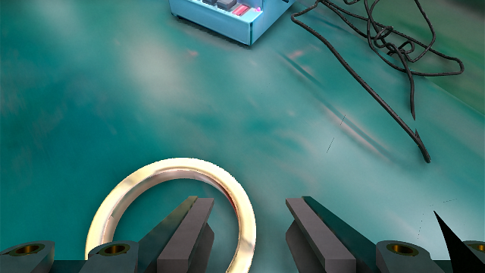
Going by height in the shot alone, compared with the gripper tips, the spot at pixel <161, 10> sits higher.
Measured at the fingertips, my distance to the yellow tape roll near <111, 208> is 9cm.
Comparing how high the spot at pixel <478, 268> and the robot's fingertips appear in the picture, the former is lower.
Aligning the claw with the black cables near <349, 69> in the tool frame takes 7cm right and 8cm up.
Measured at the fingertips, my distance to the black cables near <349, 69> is 12cm.
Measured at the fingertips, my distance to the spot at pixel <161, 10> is 27cm.
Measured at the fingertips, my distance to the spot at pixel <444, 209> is 14cm.
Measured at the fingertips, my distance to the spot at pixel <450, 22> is 36cm.
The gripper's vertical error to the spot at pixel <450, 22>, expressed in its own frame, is 17cm up.
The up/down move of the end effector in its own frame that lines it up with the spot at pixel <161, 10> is 18cm up.
